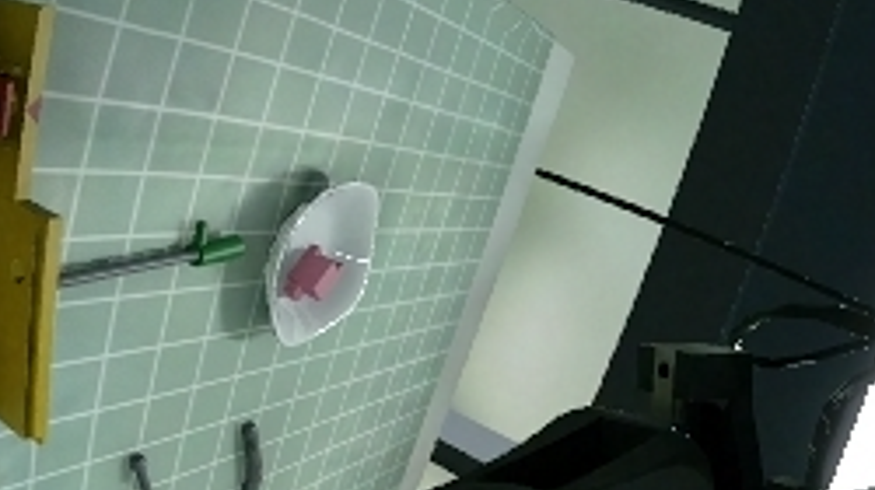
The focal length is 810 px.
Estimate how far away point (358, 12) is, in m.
0.549
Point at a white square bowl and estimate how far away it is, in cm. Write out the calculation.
Location: (344, 232)
Endpoints: (322, 192), (322, 331)
Apparent size = 331 - 192 = 139 px
Real size ≈ 11.2 cm
Distance = focal length · real size / apparent size = 810 · 11.2 / 139 = 65.3 cm
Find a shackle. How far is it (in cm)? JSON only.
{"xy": [250, 449], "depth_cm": 66.5}
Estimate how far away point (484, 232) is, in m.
0.936
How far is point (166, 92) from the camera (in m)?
0.432
